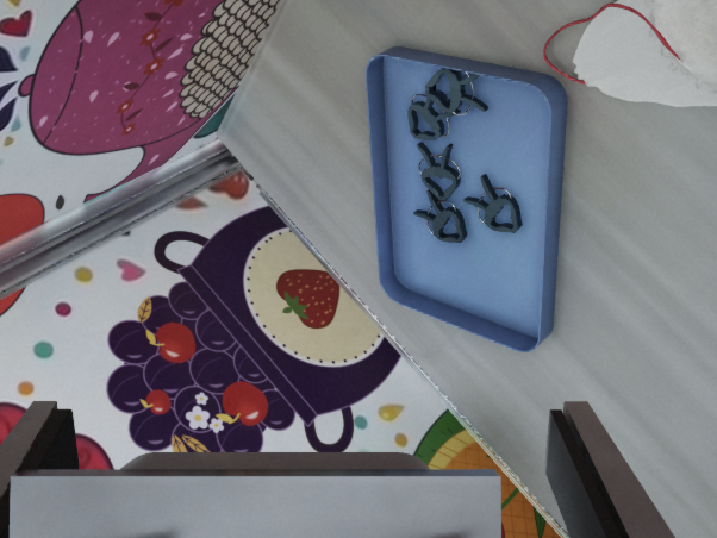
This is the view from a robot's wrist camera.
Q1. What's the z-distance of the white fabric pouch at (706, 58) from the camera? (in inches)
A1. Maybe 23.7 in.

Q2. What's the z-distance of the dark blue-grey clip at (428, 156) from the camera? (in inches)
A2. Maybe 31.8 in.

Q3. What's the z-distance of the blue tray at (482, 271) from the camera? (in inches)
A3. Maybe 33.2 in.

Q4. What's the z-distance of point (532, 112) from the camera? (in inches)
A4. Maybe 28.4 in.

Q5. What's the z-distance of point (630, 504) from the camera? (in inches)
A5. Maybe 4.9 in.

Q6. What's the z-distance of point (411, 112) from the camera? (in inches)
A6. Maybe 31.3 in.

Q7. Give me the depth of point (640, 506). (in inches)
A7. Approximately 4.9 in.

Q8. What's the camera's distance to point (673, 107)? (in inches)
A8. 25.5 in.

